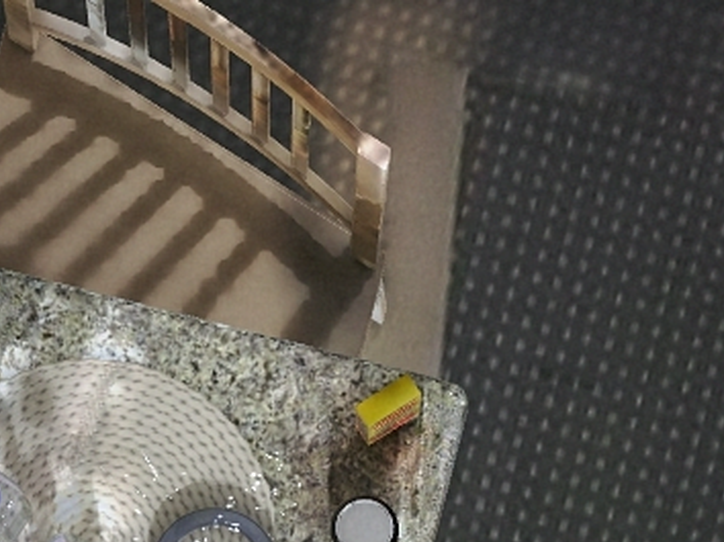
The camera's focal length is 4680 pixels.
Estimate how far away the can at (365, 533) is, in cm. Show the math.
Actual span ≈ 6.4 cm
Edges: (331, 533), (398, 533)
Apparent span = 398 - 331 = 67 px
Distance = focal length × actual span / apparent span = 4680 × 6.4 / 67 = 447.0 cm
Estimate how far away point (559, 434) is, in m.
5.589
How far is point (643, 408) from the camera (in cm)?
559.0
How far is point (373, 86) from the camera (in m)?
5.638
